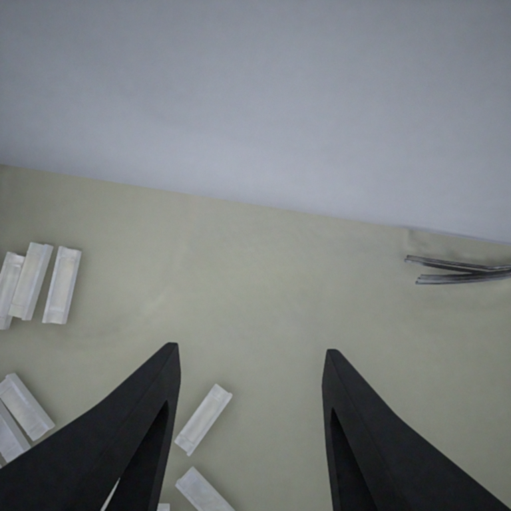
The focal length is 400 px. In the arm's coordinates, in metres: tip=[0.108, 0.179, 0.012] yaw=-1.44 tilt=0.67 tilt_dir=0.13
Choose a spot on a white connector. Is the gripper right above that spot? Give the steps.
White connector: pixel (55, 306)
Spot straight below the gripper: (253, 346)
Error right in the picture ≈ -0.079 m
Error up in the picture ≈ 0.012 m
Picture right, in the arm's axes = (cos(yaw), sin(yaw)) = (cos(-1.44), sin(-1.44)) = (0.130, -0.991)
Picture up, in the arm's axes = (-sin(yaw), cos(yaw)) = (0.991, 0.130)
Move = error right × picture right + error up × picture up = -0.079 × (0.130, -0.991) + 0.012 × (0.991, 0.130) = (0.002, 0.080) m
New position = tip + move = (0.108, 0.179) + (0.002, 0.080) = (0.110, 0.259) m
Length of the move = √(0.002² + 0.080²) = 0.080 m
Lined up (within 0.02 m)? 0.080 ≥ 0.02, so no
